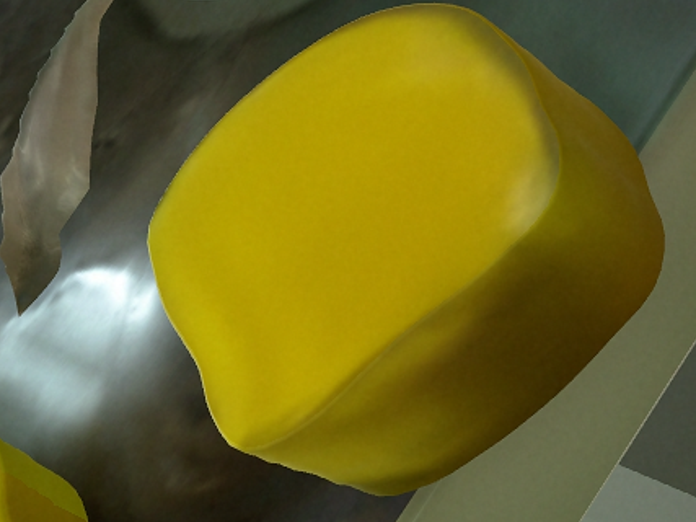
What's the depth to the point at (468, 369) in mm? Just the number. 374
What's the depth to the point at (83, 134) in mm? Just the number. 468
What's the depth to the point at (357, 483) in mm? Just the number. 387
